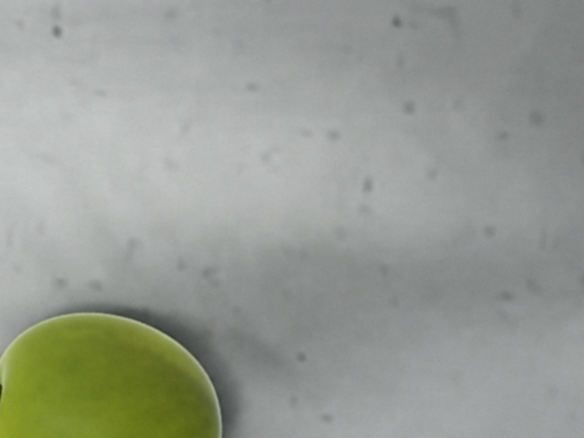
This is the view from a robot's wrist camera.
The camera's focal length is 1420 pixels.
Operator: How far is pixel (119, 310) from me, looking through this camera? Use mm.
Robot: roughly 365 mm
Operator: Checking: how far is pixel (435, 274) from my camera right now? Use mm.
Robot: roughly 364 mm
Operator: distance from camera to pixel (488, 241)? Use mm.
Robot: roughly 359 mm
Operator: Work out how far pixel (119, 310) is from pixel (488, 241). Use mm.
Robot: roughly 95 mm
